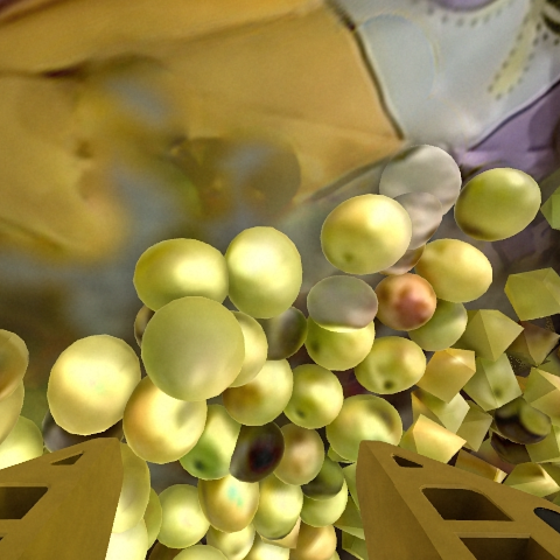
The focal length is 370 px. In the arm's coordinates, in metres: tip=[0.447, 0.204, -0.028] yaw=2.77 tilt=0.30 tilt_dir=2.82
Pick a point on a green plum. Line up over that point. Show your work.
Green plum: at (201, 347)
Spot straight below the gripper: (206, 355)
Gap right in the picture ≈ -0.001 m
Gap up in the picture ≈ 0.003 m
Picture right, in the arm's axes = (cos(yaw), sin(yaw)) = (cos(2.77), sin(2.77)) = (-0.932, 0.363)
Picture up, in the arm's axes = (-sin(yaw), cos(yaw)) = (-0.363, -0.932)
Move = gap right × picture right + gap up × picture up = -0.001 × (-0.932, 0.363) + 0.003 × (-0.363, -0.932) = (0.000, -0.003) m
Target = tip + move = (0.447, 0.204) + (0.000, -0.003) = (0.447, 0.201) m
Distance to move = √(0.000² + (-0.003)²) = 0.003 m
Lined up before moving (within 0.02 m)? 0.003 < 0.02, so yes
